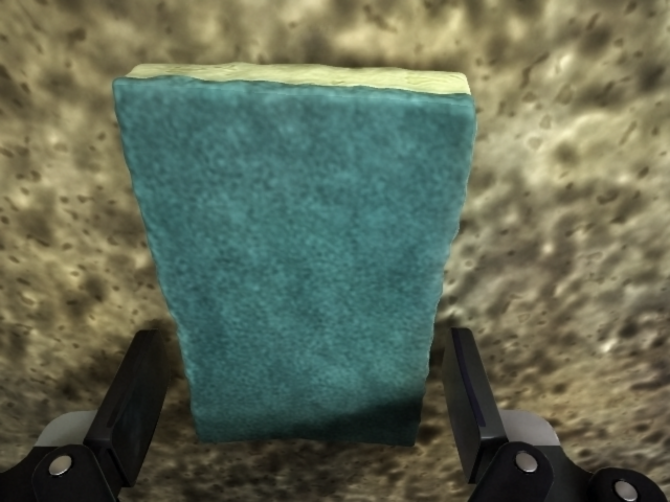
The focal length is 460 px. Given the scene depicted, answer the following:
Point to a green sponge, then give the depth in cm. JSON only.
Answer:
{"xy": [315, 345], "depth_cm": 12.5}

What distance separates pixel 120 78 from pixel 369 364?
92 millimetres

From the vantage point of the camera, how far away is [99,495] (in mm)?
93

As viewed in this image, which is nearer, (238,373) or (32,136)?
(32,136)

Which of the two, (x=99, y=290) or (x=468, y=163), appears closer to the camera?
(x=468, y=163)

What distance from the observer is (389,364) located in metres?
0.129

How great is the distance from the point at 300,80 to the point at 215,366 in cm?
8.1

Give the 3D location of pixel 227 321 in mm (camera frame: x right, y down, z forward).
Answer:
(-28, 18, 119)

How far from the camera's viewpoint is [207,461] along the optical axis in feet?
0.625

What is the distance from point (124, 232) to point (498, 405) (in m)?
0.141

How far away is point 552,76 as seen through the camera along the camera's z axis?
10.3 cm

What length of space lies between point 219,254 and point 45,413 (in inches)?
4.73

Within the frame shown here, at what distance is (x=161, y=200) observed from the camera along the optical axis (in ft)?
0.324

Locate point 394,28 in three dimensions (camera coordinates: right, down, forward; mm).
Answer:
(12, -47, 97)

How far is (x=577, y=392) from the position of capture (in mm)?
166

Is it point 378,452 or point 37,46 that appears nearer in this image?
point 37,46

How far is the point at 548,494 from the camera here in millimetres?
95

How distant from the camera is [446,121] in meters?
0.087
